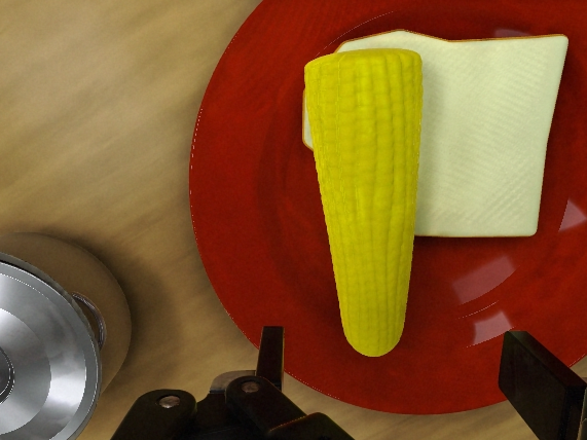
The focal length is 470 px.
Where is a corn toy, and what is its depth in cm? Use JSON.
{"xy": [384, 86], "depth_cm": 17.6}
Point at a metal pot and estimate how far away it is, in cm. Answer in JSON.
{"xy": [80, 268], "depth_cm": 25.3}
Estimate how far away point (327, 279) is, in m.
0.27
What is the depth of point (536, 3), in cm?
22.9
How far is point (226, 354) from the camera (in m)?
0.29
